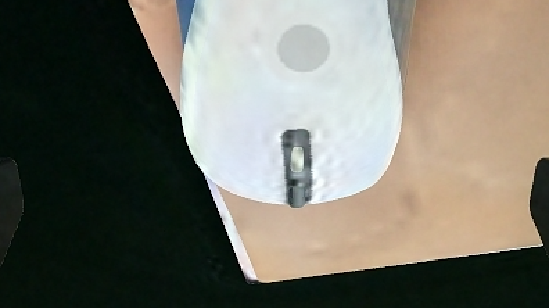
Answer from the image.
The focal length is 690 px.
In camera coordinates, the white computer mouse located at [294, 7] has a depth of 14.1 cm.
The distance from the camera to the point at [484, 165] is 22.5 cm.
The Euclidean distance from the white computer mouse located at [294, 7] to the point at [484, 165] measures 11.0 cm.
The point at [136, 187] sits 24.4 cm from the camera.
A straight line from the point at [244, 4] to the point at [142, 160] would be 10.3 cm long.
